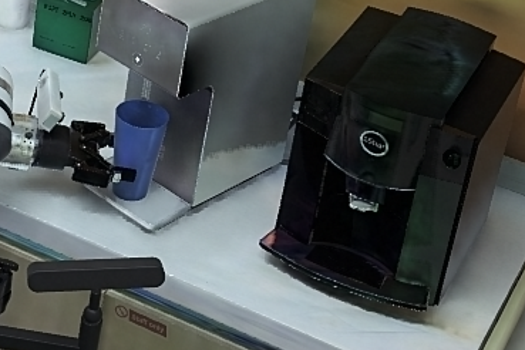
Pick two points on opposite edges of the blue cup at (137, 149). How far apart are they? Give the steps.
Actual span ~ 7.2 cm
Opposite edges: (114, 148), (159, 151)
Apparent span = sqrt((159 - 114)**2 + (151 - 148)**2) = 45 px
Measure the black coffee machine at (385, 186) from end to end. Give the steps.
Actual span ~ 47.7 cm
Opposite edges: (355, 294), (434, 13)
Apparent span = sqrt((434 - 355)**2 + (294 - 13)**2) = 292 px
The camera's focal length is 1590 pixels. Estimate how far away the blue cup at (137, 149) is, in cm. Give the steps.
Distance from the camera = focal length * actual span / apparent span = 1590 * 7.2 / 45 = 254.4 cm
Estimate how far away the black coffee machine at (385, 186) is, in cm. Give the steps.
Distance from the camera = focal length * actual span / apparent span = 1590 * 47.7 / 292 = 259.7 cm
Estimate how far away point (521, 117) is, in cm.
278.2
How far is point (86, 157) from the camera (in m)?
2.527
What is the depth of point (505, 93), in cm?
247.3
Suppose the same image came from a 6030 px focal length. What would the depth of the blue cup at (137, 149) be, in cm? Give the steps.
Distance from the camera = focal length * actual span / apparent span = 6030 * 7.2 / 45 = 964.8 cm
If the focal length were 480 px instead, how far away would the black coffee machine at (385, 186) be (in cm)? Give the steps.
Distance from the camera = focal length * actual span / apparent span = 480 * 47.7 / 292 = 78.4 cm
